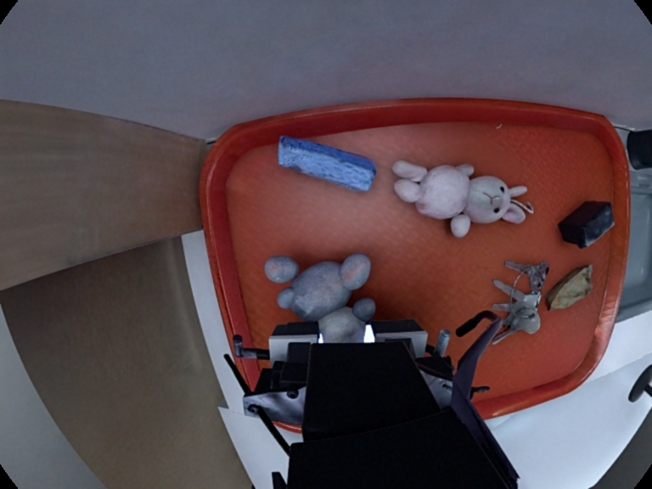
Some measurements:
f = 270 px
The gray plush animal located at (x=316, y=289) appears at a camera distance of 6.1 in.
The point at (x=325, y=229) and the black box-shaped pouch located at (x=592, y=224) sit about 8.6 in from each other.
Relative to the camera, the black box-shaped pouch located at (x=592, y=224) sits at a depth of 5.4 in.
Of the point at (x=325, y=229) and the blue sponge located at (x=334, y=165), the more distant from the viewpoint is the point at (x=325, y=229).
